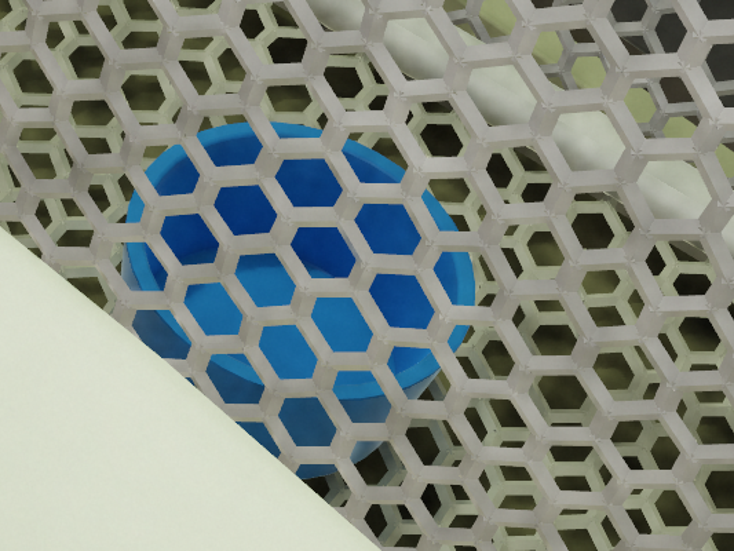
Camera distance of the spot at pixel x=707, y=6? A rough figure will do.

Roughly 108 cm.

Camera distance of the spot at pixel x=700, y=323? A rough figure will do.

Roughly 106 cm.

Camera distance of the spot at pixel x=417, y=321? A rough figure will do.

Roughly 95 cm.

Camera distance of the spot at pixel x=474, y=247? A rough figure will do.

Roughly 66 cm.

